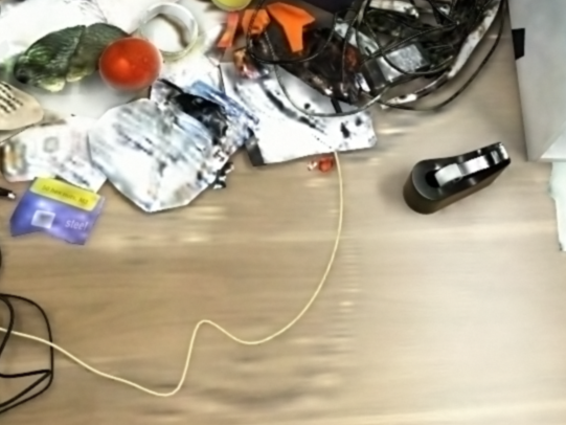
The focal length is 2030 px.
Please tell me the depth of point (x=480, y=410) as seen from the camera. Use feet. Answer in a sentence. From the viewpoint of this photo, point (x=480, y=410) is 9.3 feet away.
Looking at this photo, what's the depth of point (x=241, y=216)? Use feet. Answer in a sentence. From the lens, point (x=241, y=216) is about 9.4 feet away.
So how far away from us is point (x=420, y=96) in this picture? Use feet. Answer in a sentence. The distance between the lens and point (x=420, y=96) is 9.8 feet.
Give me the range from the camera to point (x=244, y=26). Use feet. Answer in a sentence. The distance from the camera to point (x=244, y=26) is 9.6 feet.
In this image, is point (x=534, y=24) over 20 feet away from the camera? No
